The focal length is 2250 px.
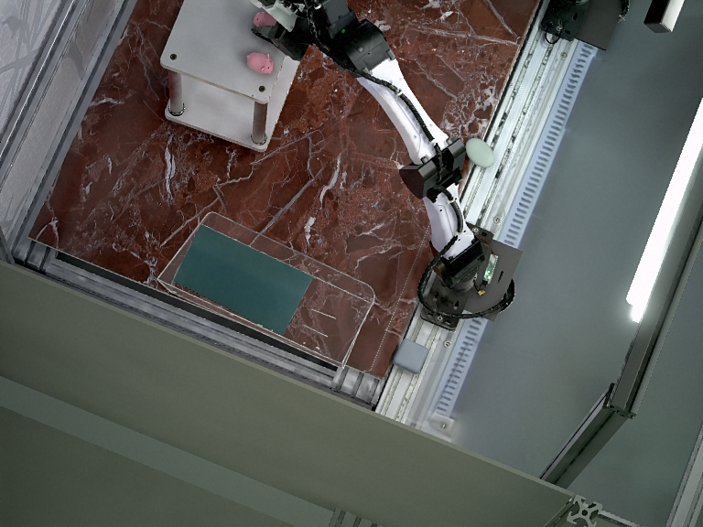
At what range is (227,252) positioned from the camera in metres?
3.764

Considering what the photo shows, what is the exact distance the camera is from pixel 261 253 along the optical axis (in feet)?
12.359

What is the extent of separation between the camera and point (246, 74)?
3850mm

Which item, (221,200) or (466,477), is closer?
(466,477)

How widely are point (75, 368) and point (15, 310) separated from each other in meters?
0.296

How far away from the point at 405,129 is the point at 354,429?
24.63 inches

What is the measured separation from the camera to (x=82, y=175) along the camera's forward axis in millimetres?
4149

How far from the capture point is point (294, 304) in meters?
3.749

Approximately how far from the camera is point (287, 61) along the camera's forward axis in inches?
163.60

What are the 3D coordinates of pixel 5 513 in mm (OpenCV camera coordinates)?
(-613, 443, 3985)

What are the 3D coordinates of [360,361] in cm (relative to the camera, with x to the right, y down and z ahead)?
(1.6, 17.9, 408.9)

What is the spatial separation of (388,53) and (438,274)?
509 mm

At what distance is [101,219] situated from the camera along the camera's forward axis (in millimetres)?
4130

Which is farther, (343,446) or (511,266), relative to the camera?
(511,266)

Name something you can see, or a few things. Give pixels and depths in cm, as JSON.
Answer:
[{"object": "clear plastic bin", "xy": [339, 299], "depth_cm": 376.2}, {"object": "pink toy", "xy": [261, 66], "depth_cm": 383.0}, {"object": "pale oval stone", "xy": [477, 145], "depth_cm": 418.8}, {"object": "teal green rectangle", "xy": [222, 265], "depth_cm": 375.8}, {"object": "blue grey block", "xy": [414, 353], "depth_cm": 407.1}]

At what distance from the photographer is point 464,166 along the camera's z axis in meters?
4.191

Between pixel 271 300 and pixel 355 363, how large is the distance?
1.268 feet

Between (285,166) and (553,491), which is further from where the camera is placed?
(285,166)
